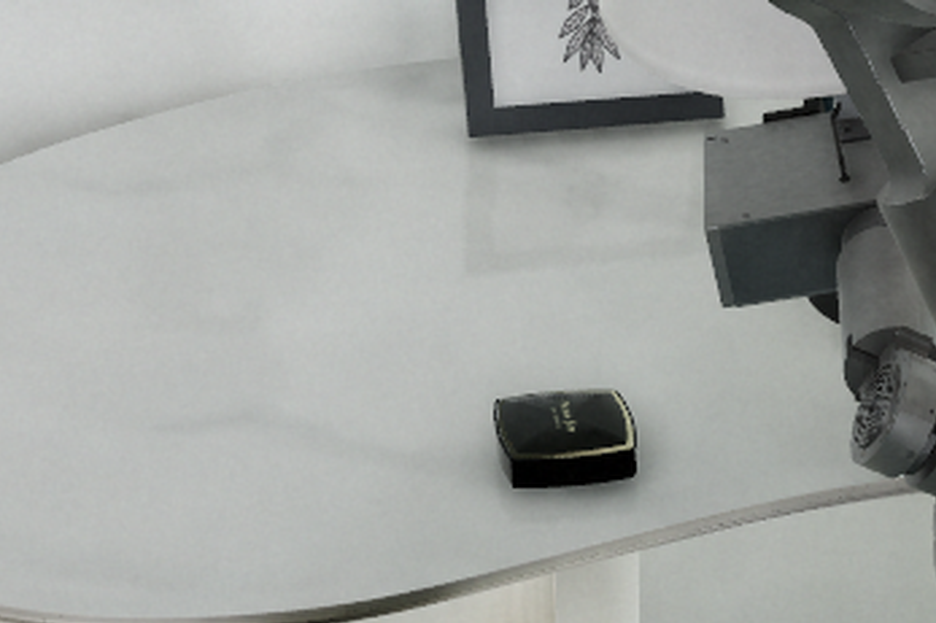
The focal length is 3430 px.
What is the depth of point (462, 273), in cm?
189.9
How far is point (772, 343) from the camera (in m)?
1.837
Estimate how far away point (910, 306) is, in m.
1.434
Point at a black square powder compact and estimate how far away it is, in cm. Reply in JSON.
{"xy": [594, 430], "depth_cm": 170.8}
